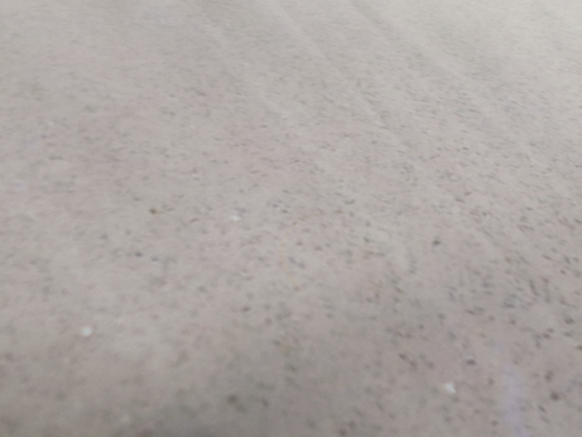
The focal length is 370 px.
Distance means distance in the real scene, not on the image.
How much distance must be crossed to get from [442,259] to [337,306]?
57mm

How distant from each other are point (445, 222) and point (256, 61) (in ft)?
0.65

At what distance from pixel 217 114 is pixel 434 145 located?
130mm

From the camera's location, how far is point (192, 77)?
0.946ft

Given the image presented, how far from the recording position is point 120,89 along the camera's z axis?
0.26m

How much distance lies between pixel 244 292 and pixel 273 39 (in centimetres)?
27.2

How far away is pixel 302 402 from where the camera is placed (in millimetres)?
110

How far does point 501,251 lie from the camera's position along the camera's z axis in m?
0.18

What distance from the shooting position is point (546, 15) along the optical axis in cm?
47.8

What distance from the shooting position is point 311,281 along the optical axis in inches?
6.01

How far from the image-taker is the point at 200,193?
0.19 meters

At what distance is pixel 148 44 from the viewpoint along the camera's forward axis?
1.069 ft

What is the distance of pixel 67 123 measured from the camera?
8.80 inches

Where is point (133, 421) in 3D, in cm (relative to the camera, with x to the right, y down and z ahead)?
(-4.9, 6.2, 9.5)

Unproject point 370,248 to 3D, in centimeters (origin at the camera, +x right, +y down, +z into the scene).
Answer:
(3.2, 1.8, 17.4)

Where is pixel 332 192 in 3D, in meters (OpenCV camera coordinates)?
(0.017, -0.006, 0.203)
